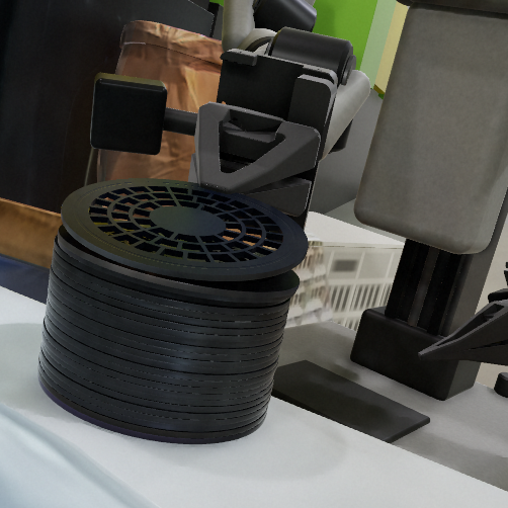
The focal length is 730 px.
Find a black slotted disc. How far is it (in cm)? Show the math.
Location: (185, 220)
Opposite edges: (61, 209), (307, 250)
Span in pixels = √((307 − 61)² + (250 − 209)²) = 249 px
Physical span ≈ 9.7 cm
Distance from the camera = focal length × physical span / span in pixels = 730 × 9.7 / 249 = 28.4 cm
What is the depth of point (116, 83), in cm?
42.2
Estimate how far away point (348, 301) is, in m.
1.752
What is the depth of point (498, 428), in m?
0.977
